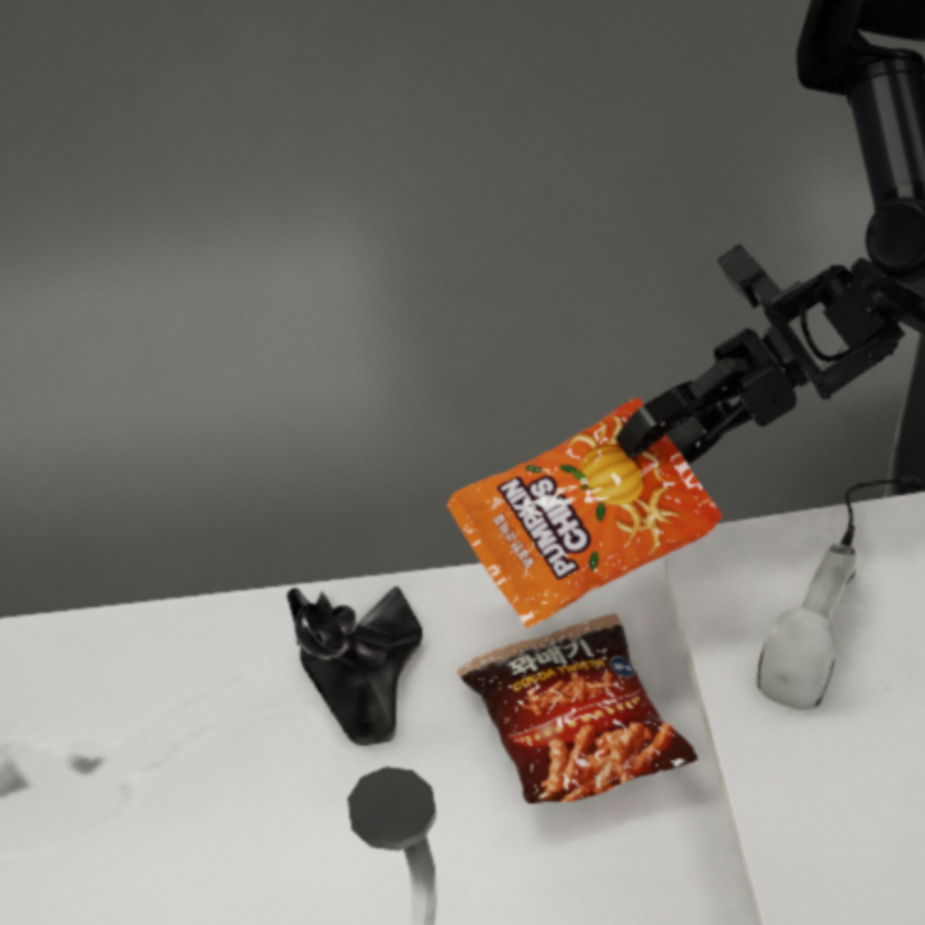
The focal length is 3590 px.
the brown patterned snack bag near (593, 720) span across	0.14 m
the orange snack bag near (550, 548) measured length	0.21 m
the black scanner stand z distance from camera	3.31 m
